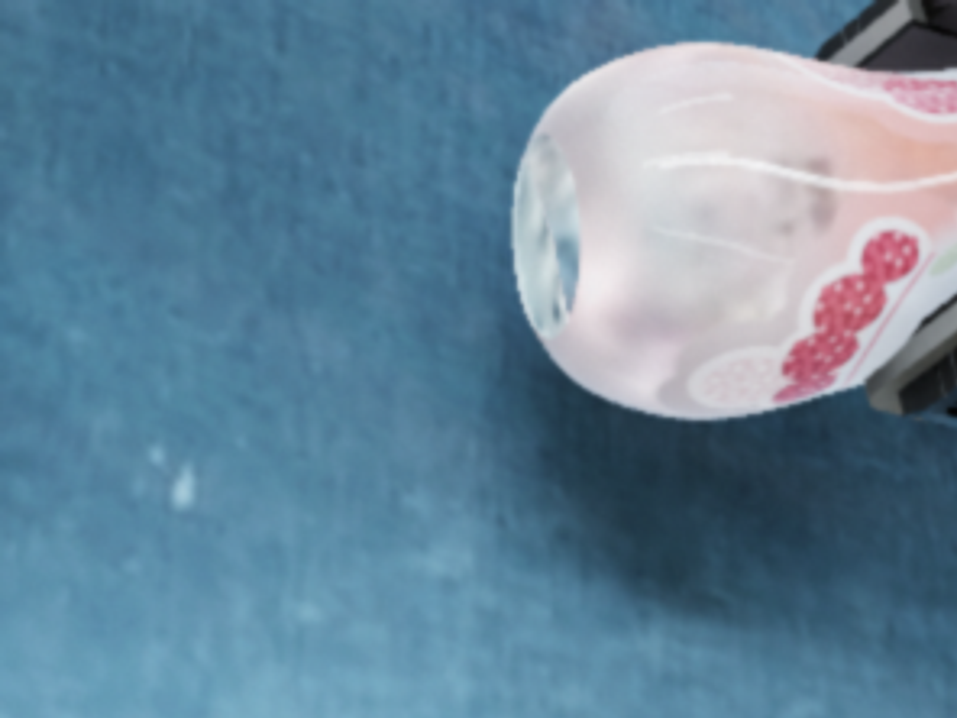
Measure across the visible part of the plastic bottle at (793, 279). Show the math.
True span ≈ 6.3 cm
Edge pixels: (789, 403), (801, 58)
Apparent span = √((801 - 789)² + (403 - 58)²) = 345 px
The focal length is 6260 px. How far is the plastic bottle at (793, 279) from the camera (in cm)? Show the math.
Distance from the camera = focal length × true span / apparent span = 6260 × 6.3 / 345 = 114.3 cm
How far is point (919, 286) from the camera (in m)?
1.138
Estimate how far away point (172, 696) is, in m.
1.107
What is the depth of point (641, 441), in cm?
119.7
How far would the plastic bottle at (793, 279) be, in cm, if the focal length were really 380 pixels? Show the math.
Distance from the camera = focal length × true span / apparent span = 380 × 6.3 / 345 = 6.9 cm
